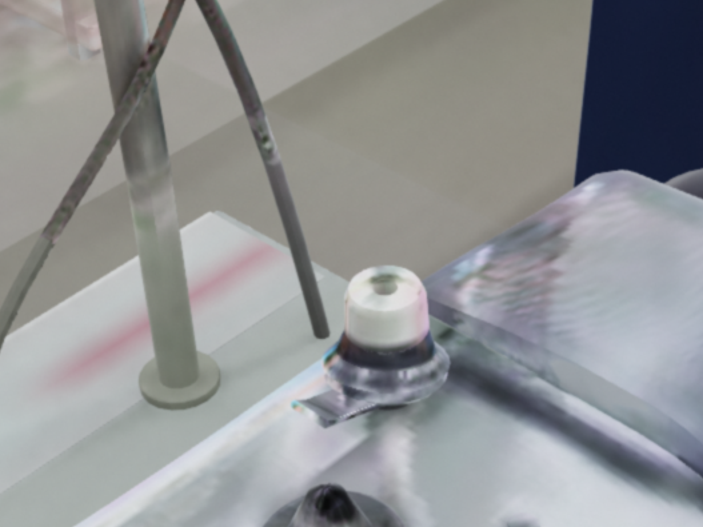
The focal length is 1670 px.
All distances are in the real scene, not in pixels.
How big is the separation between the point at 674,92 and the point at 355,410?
1.094 m

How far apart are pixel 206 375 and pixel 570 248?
325mm

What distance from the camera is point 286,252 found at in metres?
0.714

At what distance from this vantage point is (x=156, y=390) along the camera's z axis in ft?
2.104

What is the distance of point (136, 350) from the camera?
2.186 feet

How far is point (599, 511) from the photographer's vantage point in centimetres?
28.8

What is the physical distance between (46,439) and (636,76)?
850 mm

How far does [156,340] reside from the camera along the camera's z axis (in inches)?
24.80

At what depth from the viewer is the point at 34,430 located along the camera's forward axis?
63.1 cm

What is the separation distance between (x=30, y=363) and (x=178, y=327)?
2.94 inches

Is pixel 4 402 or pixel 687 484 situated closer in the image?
pixel 687 484

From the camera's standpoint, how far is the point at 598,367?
0.307 m

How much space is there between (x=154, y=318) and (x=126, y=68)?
0.354 ft

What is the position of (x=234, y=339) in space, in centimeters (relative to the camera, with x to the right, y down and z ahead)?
(-4.7, 3.0, 67.0)

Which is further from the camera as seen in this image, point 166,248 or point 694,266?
point 166,248

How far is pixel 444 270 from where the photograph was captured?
33.7 centimetres

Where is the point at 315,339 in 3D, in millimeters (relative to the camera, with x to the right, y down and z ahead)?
(-14, 30, 668)

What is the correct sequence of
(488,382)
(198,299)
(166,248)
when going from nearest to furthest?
(488,382)
(166,248)
(198,299)

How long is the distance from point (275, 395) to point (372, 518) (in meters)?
0.038

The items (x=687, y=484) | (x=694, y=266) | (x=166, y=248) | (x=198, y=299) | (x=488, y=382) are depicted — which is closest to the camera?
(x=687, y=484)

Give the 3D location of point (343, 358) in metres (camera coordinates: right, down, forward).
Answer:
(-0.001, 0.017, 0.302)

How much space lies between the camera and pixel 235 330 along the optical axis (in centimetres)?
67.4

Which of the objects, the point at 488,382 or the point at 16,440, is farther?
the point at 16,440
